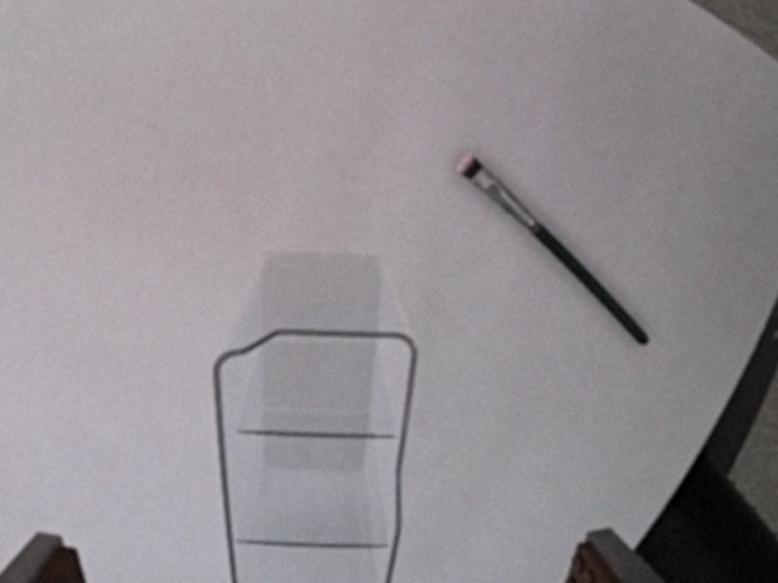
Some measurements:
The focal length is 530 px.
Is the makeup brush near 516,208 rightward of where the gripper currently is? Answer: yep
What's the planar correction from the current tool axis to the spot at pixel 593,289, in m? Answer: right by 0.137 / up by 0.017
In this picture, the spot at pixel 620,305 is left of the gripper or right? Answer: right
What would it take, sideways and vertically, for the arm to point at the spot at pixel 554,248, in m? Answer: right by 0.111 / up by 0.037
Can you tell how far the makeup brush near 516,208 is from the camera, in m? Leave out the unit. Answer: 0.224
